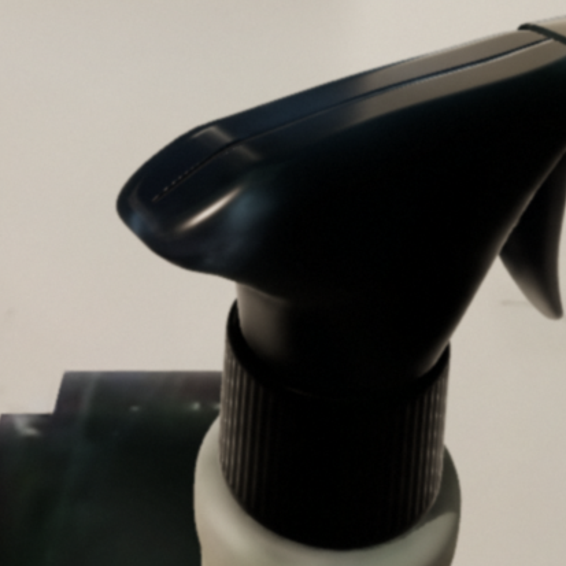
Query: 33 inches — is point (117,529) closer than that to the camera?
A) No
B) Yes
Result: B) Yes
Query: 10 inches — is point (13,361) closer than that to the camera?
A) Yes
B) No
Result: B) No
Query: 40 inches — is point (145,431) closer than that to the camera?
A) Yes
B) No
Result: A) Yes
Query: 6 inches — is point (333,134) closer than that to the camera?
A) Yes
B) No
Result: A) Yes
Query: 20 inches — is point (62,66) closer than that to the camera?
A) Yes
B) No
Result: B) No
